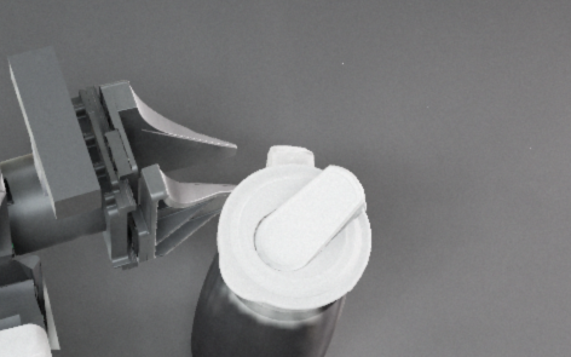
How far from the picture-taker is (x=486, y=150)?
997 millimetres

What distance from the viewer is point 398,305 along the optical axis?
36.88 inches

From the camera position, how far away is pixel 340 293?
0.688m

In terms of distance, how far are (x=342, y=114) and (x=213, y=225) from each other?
142 millimetres

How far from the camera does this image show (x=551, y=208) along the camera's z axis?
984 mm

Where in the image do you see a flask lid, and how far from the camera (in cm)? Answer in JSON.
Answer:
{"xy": [315, 248], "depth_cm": 68.9}

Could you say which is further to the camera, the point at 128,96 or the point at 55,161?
the point at 128,96

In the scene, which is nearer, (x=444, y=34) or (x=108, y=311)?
(x=108, y=311)

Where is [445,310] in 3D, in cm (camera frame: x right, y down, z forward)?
(12.1, 10.0, 94.0)

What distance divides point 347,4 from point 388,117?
0.108 m

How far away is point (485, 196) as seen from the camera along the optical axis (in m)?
0.981

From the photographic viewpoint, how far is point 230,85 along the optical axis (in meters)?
0.992

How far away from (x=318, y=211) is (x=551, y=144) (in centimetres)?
37.5

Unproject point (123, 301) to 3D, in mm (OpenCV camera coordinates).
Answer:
(-118, 90, 912)

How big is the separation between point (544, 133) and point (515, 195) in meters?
0.062

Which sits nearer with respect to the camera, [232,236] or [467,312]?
[232,236]

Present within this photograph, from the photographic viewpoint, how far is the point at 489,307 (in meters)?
0.945

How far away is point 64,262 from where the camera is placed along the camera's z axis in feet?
3.014
